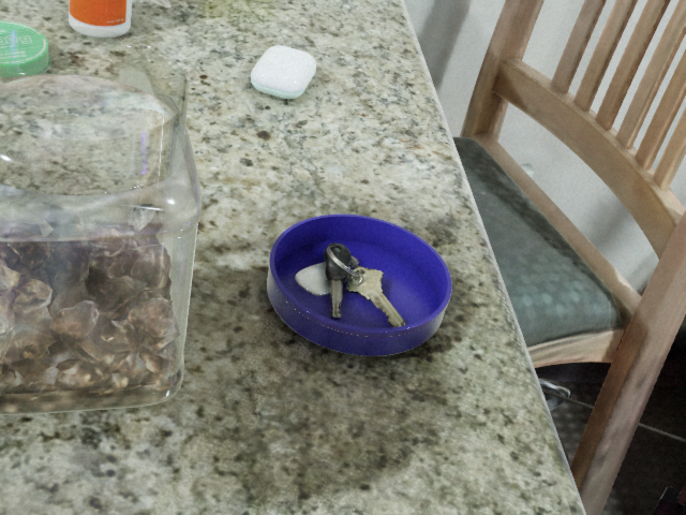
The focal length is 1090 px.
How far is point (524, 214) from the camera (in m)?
1.408
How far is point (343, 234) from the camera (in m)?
0.733
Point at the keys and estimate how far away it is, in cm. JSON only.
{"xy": [341, 269], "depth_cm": 69.4}
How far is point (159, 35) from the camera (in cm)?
92.4
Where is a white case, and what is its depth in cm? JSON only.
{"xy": [268, 76], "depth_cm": 86.3}
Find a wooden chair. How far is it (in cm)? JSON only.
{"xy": [595, 312], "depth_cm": 132.0}
